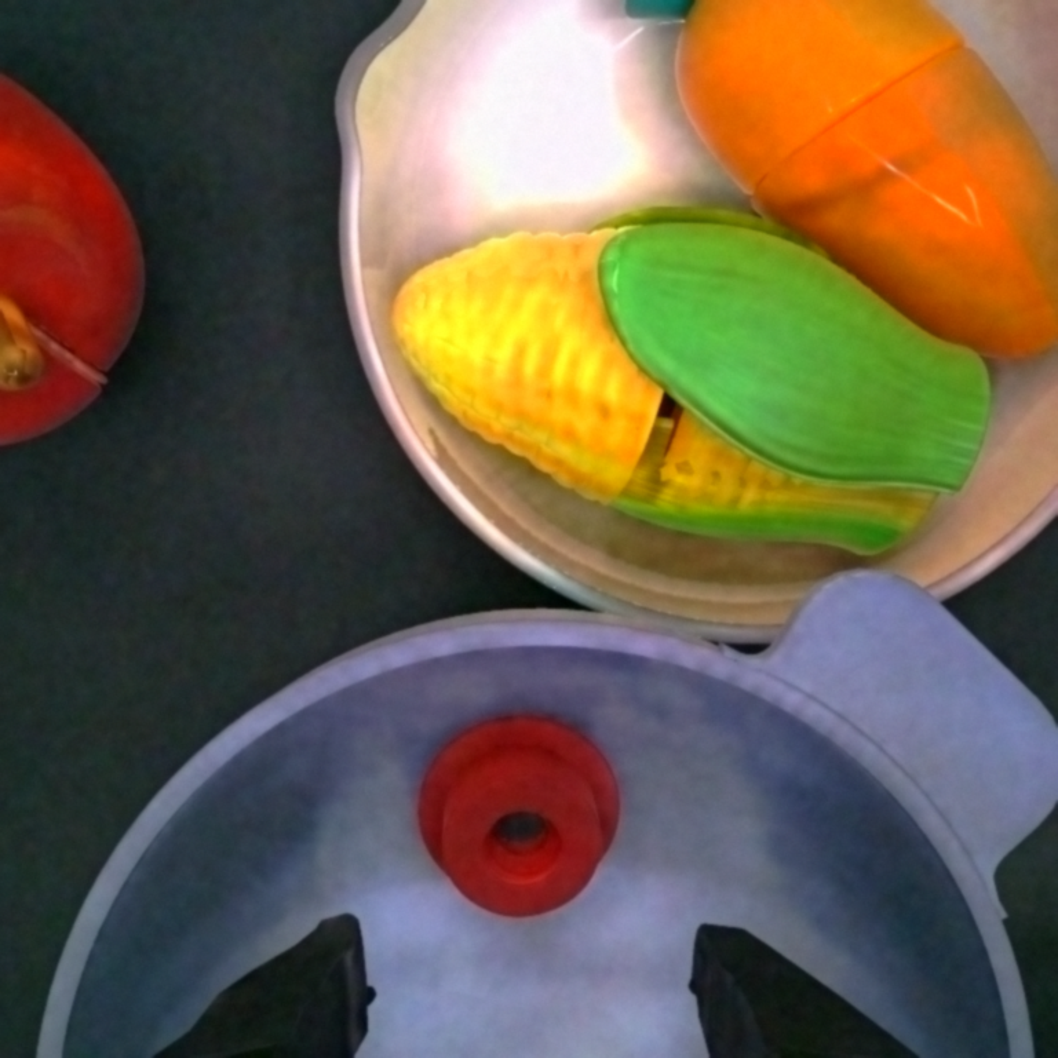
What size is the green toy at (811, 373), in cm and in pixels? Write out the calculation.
Real span ≈ 5.8 cm
Opposite edges: (604, 244), (970, 472)
Span in the image = √((970 - 604)² + (472 - 244)²) = 431 px
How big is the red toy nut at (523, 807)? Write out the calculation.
Real span ≈ 3.1 cm
Opposite edges: (451, 880), (590, 741)
Span in the image = √((590 - 451)² + (880 - 741)²) = 197 px
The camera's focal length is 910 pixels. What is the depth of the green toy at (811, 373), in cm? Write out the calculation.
Depth = focal length · real span / span in the image = 910 · 5.8 / 431 = 12.2 cm
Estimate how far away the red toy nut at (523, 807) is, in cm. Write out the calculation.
Depth = focal length · real span / span in the image = 910 · 3.1 / 197 = 14.3 cm
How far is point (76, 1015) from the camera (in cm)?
10.9
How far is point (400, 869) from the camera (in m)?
0.16
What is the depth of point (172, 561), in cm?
16.0
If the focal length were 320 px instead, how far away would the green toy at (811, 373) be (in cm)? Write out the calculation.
Depth = focal length · real span / span in the image = 320 · 5.8 / 431 = 4.3 cm
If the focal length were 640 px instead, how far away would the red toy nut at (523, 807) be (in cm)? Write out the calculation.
Depth = focal length · real span / span in the image = 640 · 3.1 / 197 = 10.1 cm
